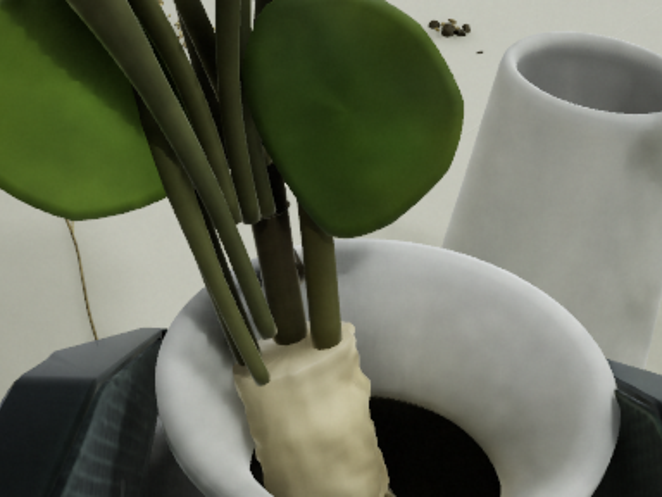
How far away does the flower bouquet located at (388, 126) sit from the point where this was shot?
About 0.085m

Range to the point at (469, 485)?
About 0.142m

For my depth test, please say which of the point at (569, 377) and the point at (426, 226) is the farther object.
The point at (426, 226)

Given 0.2m, is the point at (337, 180) nearer the camera than that? (yes/no)
Yes

Camera distance of the point at (274, 440)?
About 0.095m

Camera distance of the point at (169, 392)?
About 0.084m

Tell me the distance from the viewpoint to the point at (243, 425).
About 0.095m

